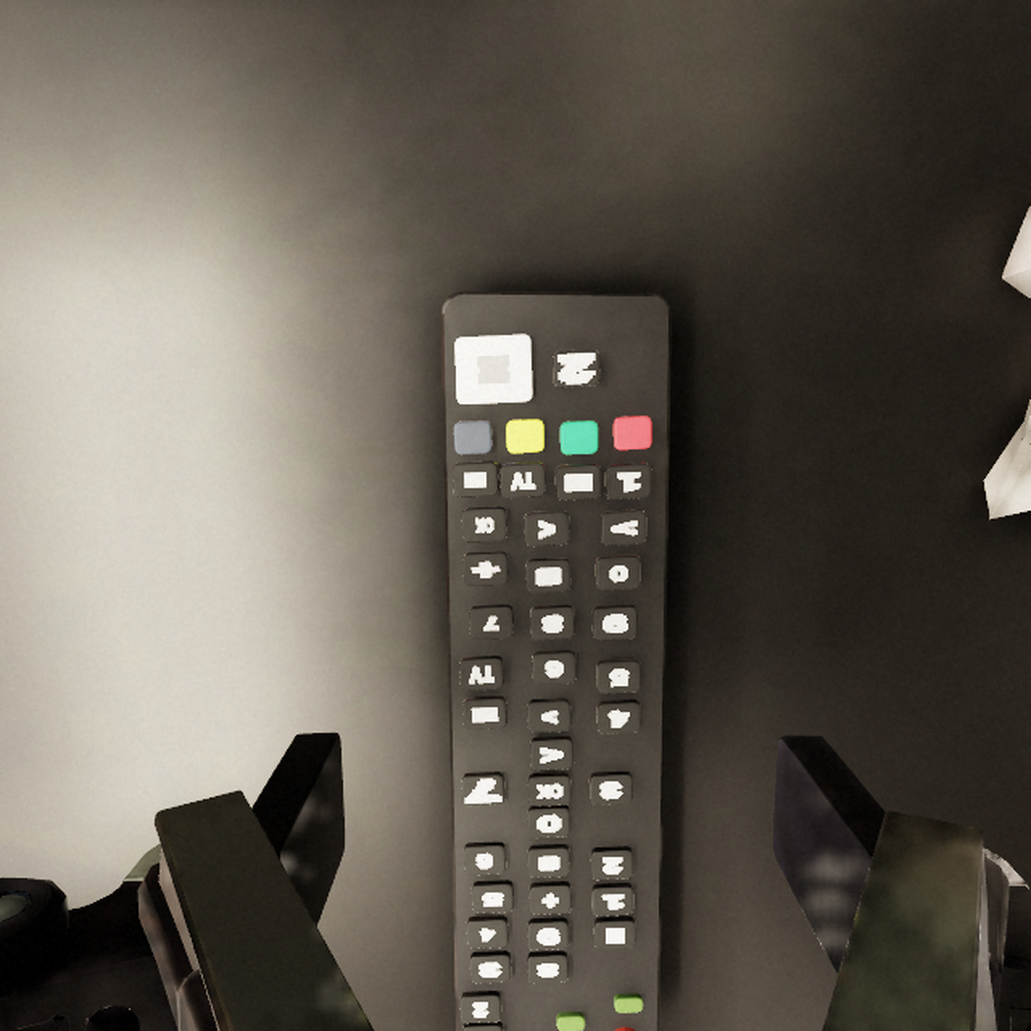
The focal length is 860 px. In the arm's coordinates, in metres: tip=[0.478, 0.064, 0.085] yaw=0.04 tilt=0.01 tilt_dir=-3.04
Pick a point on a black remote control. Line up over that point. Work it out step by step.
Black remote control: pixel (583, 521)
Where the gripper would land: (550, 719)
Offset right in the image ≈ 0.007 m
Offset up in the image ≈ 0.040 m
Image right, in the arm's axes = (cos(yaw), sin(yaw)) = (cos(0.04), sin(0.04)) = (0.999, 0.040)
Image up, in the arm's axes = (-sin(yaw), cos(yaw)) = (-0.040, 0.999)
Move = offset right × image right + offset up × image up = 0.007 × (0.999, 0.040) + 0.040 × (-0.040, 0.999) = (0.005, 0.040) m
New position = tip + move = (0.478, 0.064) + (0.005, 0.040) = (0.483, 0.104) m
Length of the move = √(0.005² + 0.040²) = 0.040 m
Lined up before the move (within 0.02 m)? 0.040 ≥ 0.02, so no
